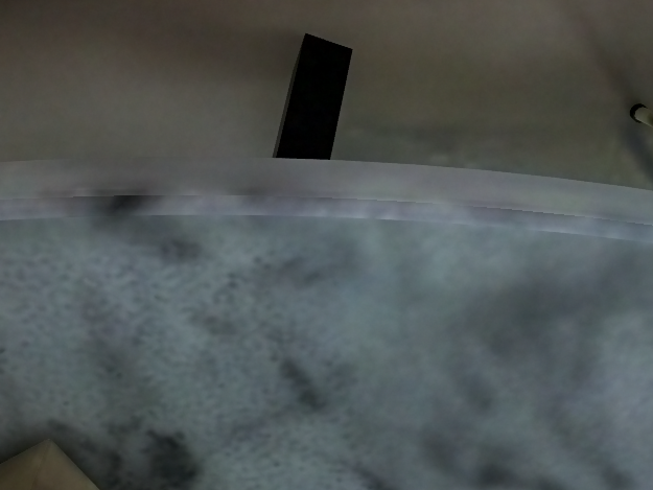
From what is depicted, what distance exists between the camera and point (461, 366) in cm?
14.9

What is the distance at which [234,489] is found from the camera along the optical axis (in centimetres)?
16.0

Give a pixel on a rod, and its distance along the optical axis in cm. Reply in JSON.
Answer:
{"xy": [637, 113], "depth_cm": 89.9}

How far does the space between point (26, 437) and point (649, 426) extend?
0.112m

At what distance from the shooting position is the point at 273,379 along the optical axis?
14.9 cm

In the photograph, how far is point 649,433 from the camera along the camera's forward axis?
157mm

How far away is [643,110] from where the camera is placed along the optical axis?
2.931 feet

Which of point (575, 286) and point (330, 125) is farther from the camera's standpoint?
point (330, 125)

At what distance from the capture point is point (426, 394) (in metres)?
0.152

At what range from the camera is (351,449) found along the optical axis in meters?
0.156

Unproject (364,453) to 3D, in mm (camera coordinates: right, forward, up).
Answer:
(7, 157, -38)

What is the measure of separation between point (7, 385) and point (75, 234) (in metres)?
0.032

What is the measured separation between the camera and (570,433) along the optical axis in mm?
157

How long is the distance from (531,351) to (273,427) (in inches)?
1.86

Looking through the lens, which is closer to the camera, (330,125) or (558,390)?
(558,390)

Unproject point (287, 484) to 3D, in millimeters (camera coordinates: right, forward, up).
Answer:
(-7, 159, -44)

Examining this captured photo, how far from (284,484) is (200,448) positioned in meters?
0.017
